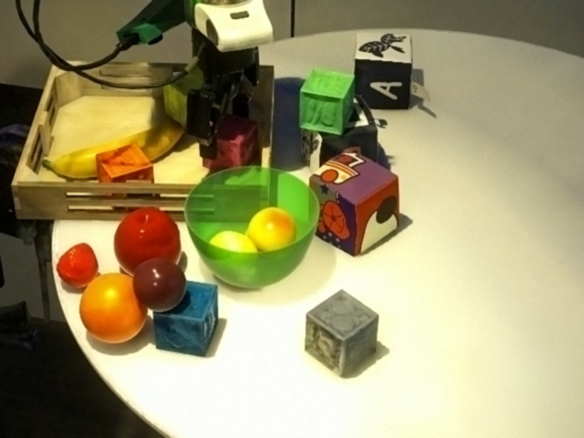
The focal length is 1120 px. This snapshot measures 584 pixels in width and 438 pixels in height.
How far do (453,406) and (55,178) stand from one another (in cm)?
58.7

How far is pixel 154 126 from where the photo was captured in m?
1.491

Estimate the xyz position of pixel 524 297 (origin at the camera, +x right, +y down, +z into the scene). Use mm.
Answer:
(258, 88, 1243)

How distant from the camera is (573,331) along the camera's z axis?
1202 millimetres

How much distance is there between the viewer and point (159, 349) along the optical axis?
117.1 centimetres

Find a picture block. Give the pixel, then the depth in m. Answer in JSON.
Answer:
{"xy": [375, 213], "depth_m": 1.276}

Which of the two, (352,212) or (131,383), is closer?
(131,383)

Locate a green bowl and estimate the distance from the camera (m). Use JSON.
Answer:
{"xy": [224, 194], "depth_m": 1.290}

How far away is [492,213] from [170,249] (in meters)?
0.401

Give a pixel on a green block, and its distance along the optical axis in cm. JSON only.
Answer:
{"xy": [318, 90], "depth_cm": 132.9}

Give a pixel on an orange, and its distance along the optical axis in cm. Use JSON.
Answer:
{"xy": [112, 297], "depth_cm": 113.4}

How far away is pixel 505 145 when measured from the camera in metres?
1.473

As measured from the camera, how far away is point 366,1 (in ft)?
6.669

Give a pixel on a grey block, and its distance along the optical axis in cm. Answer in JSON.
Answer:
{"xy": [345, 321], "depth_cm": 113.2}

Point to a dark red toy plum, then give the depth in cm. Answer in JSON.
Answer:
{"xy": [161, 274], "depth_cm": 112.0}

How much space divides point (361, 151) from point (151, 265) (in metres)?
0.360

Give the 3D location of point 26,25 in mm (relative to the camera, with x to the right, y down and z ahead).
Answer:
(-277, -202, 1168)

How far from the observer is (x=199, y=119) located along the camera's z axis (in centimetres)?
130.6

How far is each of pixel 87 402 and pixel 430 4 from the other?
3.895 ft

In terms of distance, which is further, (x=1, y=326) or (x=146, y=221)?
(x=1, y=326)

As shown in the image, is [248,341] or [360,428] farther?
[248,341]

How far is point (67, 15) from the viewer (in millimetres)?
2183

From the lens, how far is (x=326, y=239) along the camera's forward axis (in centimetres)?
130.9
